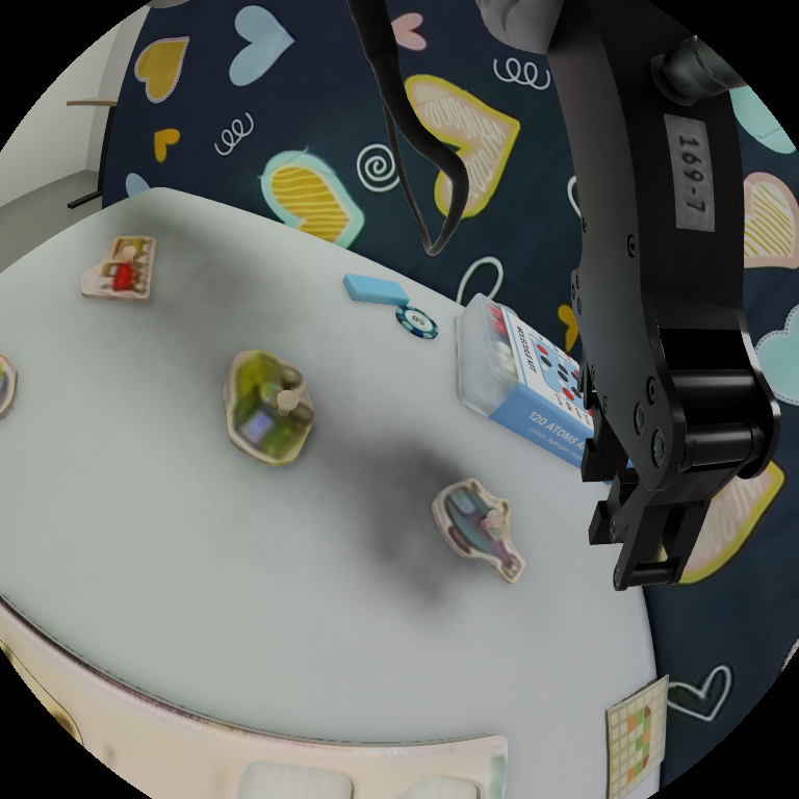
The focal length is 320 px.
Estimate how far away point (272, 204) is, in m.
0.29
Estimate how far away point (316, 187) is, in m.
0.27
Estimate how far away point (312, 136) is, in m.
0.23
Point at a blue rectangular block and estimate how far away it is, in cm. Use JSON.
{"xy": [363, 286], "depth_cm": 24.9}
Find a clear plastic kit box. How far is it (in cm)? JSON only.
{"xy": [469, 382], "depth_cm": 22.2}
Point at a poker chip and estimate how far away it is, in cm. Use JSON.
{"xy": [418, 325], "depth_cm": 26.1}
